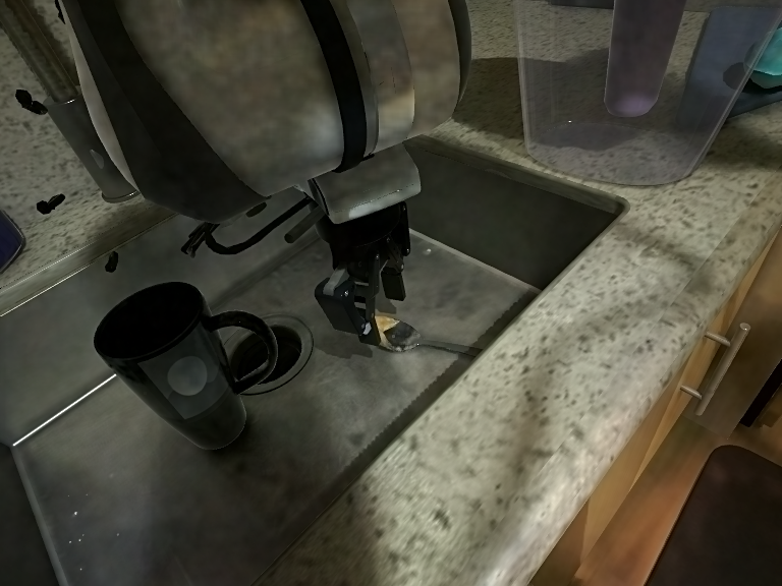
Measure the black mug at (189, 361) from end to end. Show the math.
Actual size: about 13.8 cm
Edge pixels: (103, 318), (245, 390)
Size in the image = sqrt((245 - 103)^2 + (390 - 318)^2) = 159 px
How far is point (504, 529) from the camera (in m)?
0.232
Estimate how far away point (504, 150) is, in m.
0.482
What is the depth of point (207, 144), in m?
0.186
